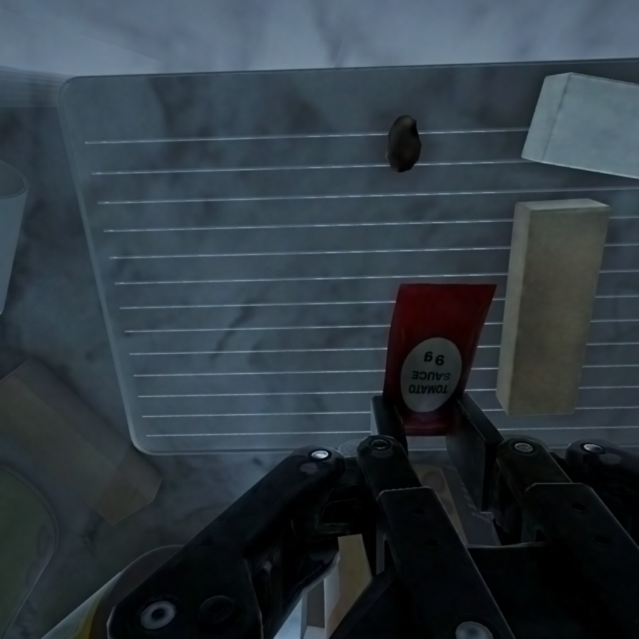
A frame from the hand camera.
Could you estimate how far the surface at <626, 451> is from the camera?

4.6 inches

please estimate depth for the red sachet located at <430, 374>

5.9 inches

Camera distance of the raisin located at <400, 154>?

6.0 inches

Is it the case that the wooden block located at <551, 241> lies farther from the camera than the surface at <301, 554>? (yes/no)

yes

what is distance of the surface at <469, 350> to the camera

5.8 inches

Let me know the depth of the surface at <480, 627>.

2.6 inches

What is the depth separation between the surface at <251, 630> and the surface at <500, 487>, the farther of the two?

2.0 inches

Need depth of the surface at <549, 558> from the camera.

3.5 inches

